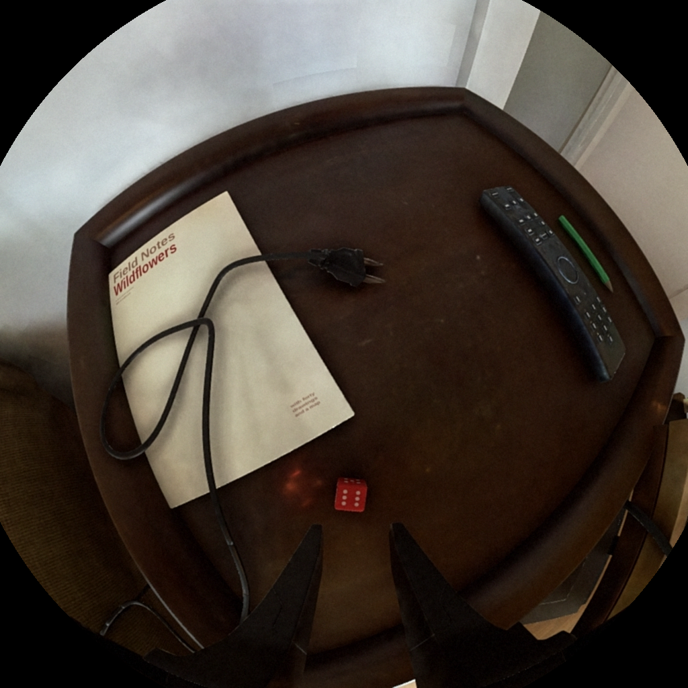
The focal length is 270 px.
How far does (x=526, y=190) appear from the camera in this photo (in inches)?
7.43

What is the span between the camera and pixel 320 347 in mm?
145

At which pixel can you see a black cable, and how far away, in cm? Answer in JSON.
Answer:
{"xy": [349, 270], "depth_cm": 14.0}

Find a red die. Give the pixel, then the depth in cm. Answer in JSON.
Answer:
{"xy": [352, 494], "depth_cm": 11.0}

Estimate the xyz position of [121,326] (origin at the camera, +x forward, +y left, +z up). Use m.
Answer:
(0.142, 0.156, 0.012)

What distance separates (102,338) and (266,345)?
0.128m

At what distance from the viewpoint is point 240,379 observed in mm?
133

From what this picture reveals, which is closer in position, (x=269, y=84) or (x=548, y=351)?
(x=548, y=351)

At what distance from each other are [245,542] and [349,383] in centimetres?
11.1

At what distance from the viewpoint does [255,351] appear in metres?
0.137

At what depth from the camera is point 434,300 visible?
15.3cm

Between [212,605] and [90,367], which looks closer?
[212,605]

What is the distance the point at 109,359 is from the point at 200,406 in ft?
0.275

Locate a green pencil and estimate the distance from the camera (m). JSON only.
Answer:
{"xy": [582, 244], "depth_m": 0.165}

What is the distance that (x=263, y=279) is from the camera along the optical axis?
149 millimetres

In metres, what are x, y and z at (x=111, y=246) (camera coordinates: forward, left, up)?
(0.170, 0.216, 0.090)

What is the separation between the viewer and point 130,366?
134 mm

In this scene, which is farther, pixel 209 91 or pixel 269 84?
pixel 269 84

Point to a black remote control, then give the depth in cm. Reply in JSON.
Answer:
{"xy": [502, 206], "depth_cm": 15.6}

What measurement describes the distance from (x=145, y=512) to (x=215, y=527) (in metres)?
0.042

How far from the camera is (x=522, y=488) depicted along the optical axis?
0.394 ft
